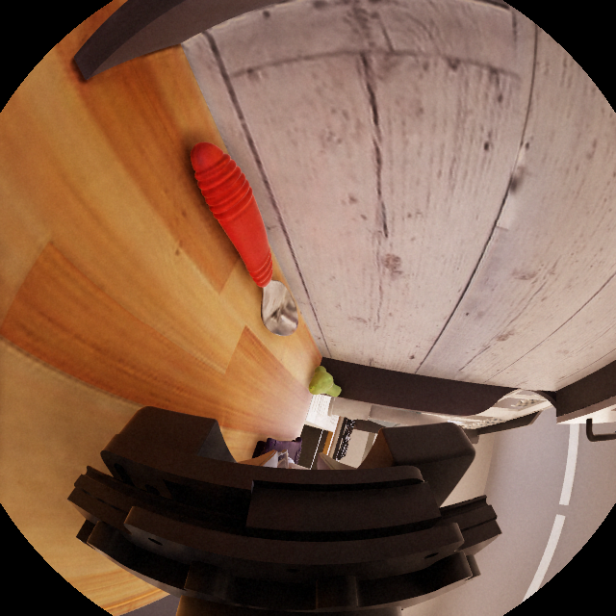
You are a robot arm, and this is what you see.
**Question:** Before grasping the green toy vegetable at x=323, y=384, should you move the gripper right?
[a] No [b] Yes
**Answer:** [b]

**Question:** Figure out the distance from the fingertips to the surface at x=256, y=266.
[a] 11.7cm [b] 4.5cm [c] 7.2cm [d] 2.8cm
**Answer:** [a]

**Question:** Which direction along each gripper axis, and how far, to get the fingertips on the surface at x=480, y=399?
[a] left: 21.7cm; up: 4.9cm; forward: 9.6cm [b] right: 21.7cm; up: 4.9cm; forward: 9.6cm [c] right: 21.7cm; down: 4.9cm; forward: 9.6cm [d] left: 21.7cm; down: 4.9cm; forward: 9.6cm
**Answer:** [c]

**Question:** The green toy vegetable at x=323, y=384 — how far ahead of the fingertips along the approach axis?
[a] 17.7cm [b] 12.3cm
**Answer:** [b]

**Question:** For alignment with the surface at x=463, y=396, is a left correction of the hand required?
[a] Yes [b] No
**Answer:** [b]

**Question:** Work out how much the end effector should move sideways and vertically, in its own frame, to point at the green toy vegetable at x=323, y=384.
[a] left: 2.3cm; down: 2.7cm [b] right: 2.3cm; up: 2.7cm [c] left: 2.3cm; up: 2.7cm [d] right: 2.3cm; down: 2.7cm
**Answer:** [d]

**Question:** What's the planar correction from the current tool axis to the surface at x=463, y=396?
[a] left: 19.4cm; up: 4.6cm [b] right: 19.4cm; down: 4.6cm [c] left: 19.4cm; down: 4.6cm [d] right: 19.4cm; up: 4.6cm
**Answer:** [b]

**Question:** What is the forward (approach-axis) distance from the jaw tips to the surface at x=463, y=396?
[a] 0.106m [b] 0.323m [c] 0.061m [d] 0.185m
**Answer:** [a]

